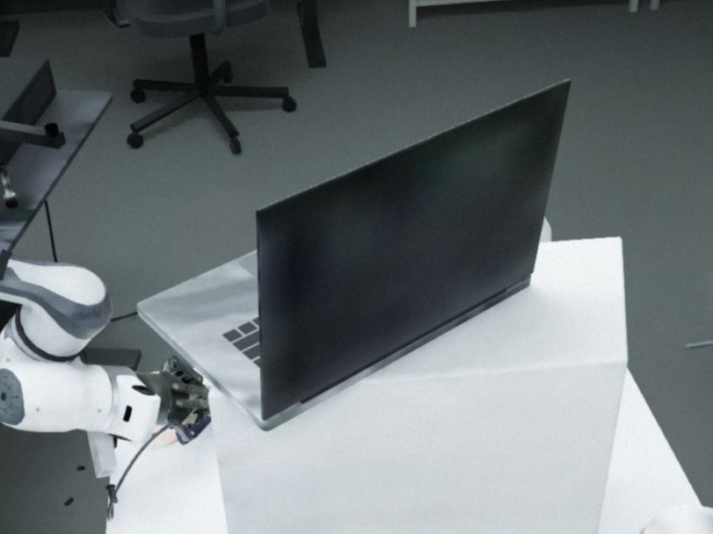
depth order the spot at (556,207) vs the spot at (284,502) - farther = the spot at (556,207)
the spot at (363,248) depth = 93 centimeters
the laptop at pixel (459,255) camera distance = 104 centimeters
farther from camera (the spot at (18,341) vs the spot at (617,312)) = the spot at (18,341)
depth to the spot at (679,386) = 259 centimeters
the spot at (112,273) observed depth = 306 centimeters
